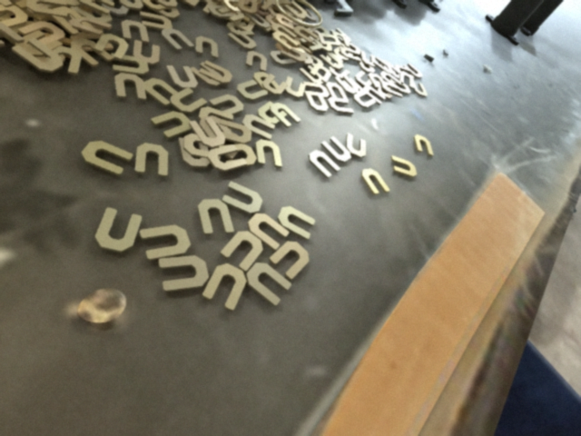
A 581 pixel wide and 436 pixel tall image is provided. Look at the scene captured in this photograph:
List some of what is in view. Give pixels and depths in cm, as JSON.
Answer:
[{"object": "beige clip", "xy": [258, 234], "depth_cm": 11.6}]

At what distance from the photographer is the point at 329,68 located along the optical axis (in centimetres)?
19.1

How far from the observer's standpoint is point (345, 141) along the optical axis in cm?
16.4

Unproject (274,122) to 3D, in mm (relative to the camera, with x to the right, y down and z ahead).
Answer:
(-6, -36, 150)

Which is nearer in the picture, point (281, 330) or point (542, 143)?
point (281, 330)

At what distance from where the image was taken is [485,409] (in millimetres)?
115

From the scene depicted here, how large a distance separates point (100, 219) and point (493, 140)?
209mm

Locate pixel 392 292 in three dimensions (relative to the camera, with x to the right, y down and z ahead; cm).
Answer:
(3.3, 2.4, 12.7)

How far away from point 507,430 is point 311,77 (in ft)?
3.17

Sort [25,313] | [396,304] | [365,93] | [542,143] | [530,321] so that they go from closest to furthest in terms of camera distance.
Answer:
[25,313] < [396,304] < [530,321] < [365,93] < [542,143]

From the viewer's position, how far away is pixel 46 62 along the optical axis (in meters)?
0.12

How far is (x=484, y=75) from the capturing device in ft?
0.92

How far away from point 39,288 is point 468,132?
21.0 cm

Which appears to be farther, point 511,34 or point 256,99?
point 511,34

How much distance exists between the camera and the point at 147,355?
3.43 inches

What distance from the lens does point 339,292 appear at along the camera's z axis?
4.65 inches

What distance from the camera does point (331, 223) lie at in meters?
0.13

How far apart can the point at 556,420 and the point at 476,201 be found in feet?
2.77
